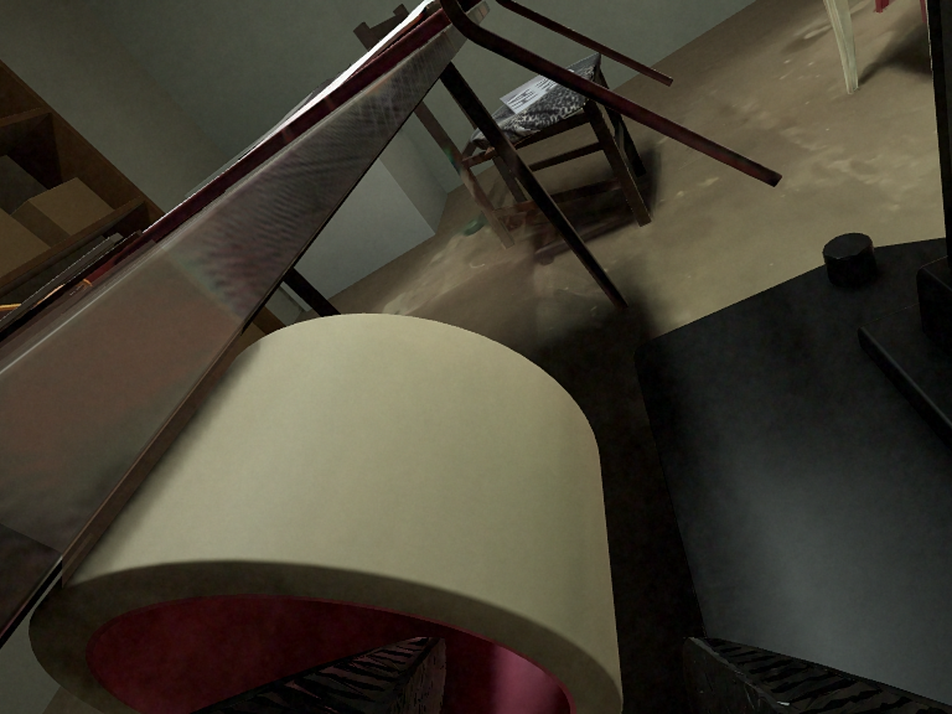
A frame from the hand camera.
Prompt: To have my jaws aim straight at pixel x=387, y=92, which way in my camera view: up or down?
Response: Up

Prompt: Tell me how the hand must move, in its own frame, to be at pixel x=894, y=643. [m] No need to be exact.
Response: 0.27 m right; 0.14 m down; 0.29 m forward

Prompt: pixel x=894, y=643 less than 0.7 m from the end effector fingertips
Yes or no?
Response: Yes

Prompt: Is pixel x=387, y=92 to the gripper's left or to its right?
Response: Left

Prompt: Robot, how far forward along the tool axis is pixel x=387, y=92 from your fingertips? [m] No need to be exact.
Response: 0.12 m

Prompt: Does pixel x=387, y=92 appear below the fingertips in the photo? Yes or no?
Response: No

